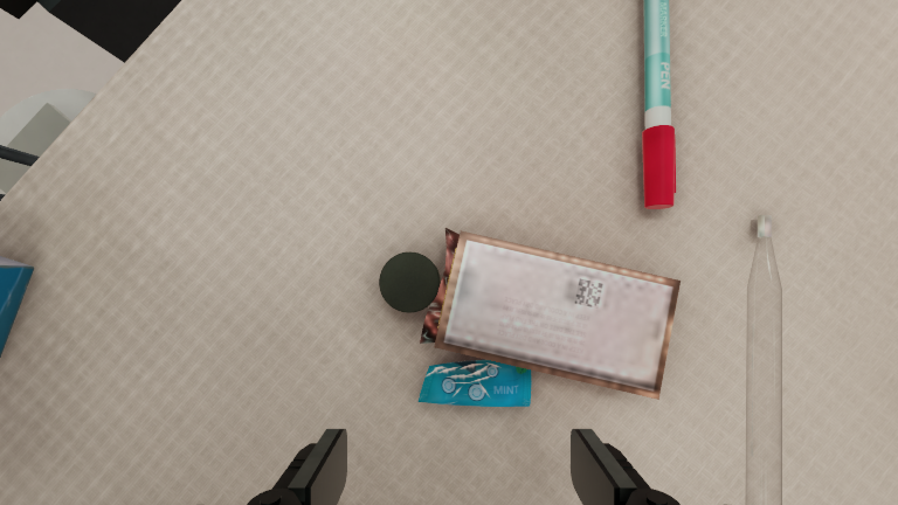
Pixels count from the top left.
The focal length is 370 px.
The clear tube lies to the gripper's right.
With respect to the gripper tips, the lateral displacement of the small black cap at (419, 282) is 0.019 m left.
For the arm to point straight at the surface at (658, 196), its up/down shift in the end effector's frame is 0.105 m up.
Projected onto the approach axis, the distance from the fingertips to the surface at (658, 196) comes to 0.052 m.
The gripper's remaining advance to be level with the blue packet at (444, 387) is 0.050 m.
